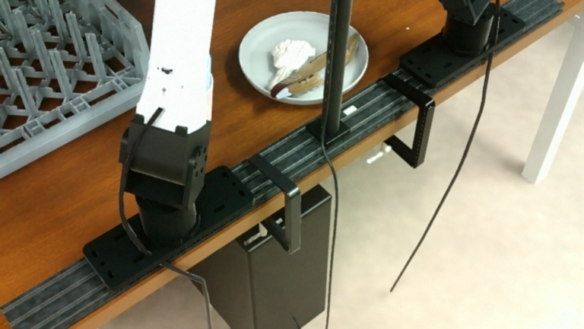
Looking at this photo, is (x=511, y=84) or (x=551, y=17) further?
(x=511, y=84)

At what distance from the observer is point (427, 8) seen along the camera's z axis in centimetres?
117.6

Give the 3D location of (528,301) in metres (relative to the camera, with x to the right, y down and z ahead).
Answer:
(0.528, 0.304, 1.683)

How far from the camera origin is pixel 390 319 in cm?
165.6

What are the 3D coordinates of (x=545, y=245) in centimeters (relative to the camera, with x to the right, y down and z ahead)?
(59.7, 19.1, 177.7)

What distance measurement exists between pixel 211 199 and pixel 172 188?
3.51 inches

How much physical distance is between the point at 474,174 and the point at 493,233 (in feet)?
0.590

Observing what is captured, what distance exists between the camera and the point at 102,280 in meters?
0.839

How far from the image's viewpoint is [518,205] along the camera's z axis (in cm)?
185.2

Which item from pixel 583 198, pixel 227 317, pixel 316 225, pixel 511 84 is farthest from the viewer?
pixel 511 84

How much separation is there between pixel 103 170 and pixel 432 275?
973 mm

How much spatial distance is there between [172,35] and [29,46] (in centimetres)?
42.4

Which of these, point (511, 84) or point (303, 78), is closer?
point (303, 78)

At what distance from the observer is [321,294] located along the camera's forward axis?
1.593m

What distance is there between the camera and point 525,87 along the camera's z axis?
2.109 metres

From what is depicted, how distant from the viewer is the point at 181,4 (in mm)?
725

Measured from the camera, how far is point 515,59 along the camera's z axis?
218.3 cm
